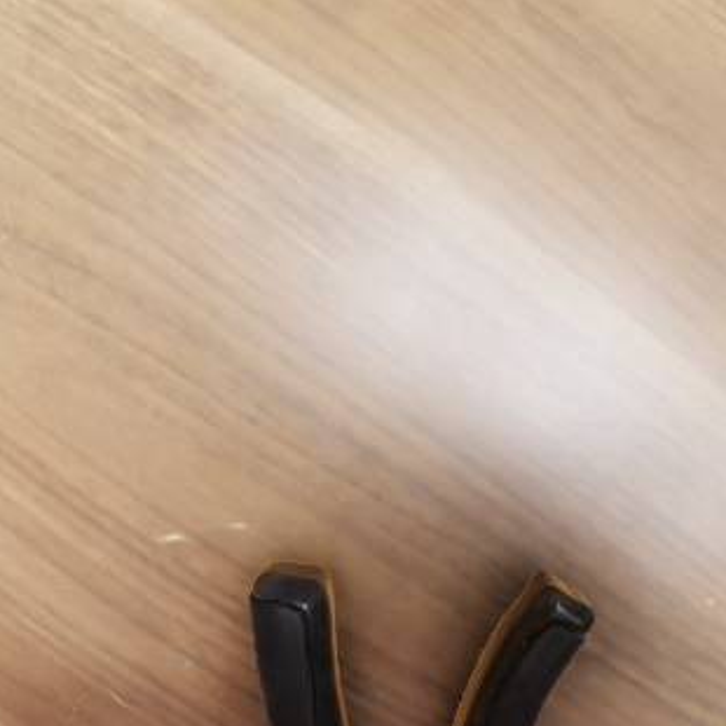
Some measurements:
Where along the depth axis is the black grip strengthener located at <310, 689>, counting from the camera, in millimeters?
Maybe 163 mm.
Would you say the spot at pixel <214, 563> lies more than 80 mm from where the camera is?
yes
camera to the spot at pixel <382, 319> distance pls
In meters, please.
Approximately 0.19 m.
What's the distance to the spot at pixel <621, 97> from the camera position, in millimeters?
Maybe 182 mm.
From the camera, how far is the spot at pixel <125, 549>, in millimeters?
Maybe 188 mm.
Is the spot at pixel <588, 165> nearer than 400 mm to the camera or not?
yes
